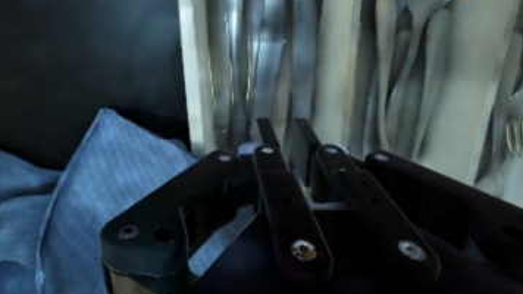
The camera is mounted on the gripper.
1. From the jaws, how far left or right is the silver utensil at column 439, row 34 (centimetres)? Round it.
12 centimetres to the right
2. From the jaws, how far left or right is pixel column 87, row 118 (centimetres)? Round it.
14 centimetres to the left
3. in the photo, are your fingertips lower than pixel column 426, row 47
yes
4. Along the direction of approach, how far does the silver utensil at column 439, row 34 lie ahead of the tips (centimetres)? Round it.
around 5 centimetres
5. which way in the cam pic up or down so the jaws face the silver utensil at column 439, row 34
up
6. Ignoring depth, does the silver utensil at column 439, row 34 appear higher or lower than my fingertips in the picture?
higher
